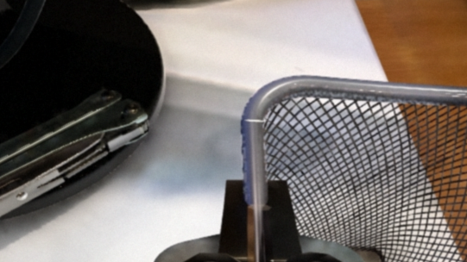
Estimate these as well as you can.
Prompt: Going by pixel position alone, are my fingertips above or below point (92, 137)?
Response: below

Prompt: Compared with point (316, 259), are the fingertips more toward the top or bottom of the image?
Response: top

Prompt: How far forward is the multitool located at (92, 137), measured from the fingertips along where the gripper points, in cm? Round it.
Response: 9 cm

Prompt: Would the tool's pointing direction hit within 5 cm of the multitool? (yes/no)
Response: no

